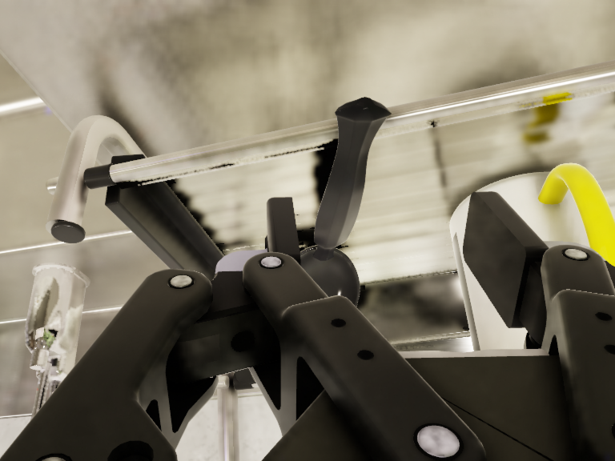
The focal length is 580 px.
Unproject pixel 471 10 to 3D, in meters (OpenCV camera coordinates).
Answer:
(0.079, -0.106, 0.286)

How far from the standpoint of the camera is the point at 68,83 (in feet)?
1.018

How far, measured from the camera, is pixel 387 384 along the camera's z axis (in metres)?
0.082

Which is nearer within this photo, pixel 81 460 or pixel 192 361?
pixel 81 460

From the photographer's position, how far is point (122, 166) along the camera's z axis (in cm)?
27.6

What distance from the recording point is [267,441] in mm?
497

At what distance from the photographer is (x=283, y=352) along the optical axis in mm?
104

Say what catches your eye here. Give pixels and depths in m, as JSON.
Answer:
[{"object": "black spoon", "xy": [333, 280], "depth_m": 0.405}, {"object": "small water tap", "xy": [44, 340], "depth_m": 0.466}]

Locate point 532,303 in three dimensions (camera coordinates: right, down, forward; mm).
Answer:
(50, 16, 134)

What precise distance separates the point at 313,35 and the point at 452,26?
2.70 inches

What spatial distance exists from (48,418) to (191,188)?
248 mm

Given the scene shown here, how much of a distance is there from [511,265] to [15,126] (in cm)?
53.7

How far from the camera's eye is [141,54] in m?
0.296

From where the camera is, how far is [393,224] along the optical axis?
1.207 ft

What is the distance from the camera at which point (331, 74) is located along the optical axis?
0.317 metres

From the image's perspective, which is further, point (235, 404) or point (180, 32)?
point (235, 404)

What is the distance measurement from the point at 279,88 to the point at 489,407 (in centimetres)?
26.3
